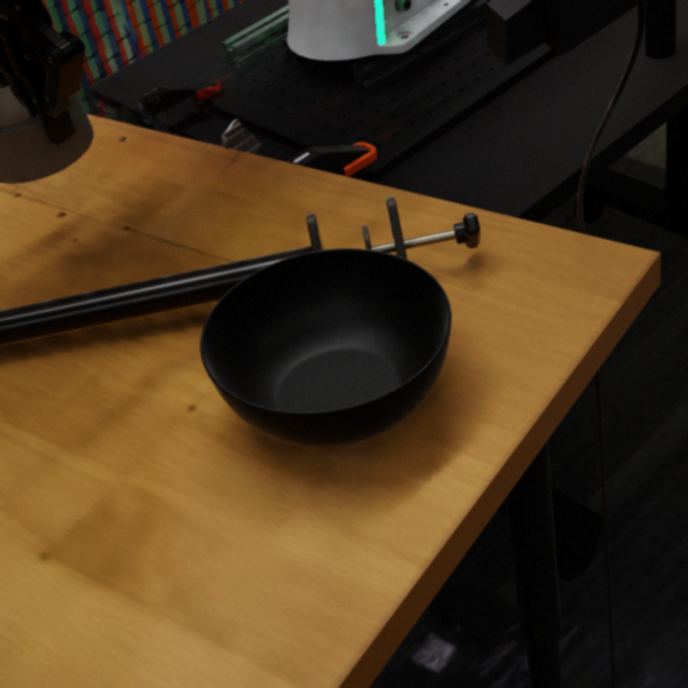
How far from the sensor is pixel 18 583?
75.9 centimetres

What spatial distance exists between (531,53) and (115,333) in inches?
24.14

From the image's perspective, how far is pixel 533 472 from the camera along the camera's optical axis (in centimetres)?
102.2

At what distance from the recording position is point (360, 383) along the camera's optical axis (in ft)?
2.754

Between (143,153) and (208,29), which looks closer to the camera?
(143,153)

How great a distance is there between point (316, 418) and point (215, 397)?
0.482 ft

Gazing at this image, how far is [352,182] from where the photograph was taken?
3.452 ft

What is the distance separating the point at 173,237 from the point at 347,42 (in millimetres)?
367

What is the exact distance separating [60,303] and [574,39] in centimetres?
47.9

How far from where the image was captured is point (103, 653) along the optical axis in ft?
2.315

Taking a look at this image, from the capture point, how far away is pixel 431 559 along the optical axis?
0.718m

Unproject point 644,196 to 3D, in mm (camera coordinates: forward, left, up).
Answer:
(2109, -533, 262)

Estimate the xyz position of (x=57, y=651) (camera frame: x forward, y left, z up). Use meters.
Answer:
(0.712, 0.171, -0.184)

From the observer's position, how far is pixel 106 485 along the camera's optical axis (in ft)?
2.668

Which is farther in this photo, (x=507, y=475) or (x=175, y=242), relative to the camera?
(x=175, y=242)

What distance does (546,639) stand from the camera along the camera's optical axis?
3.870 feet
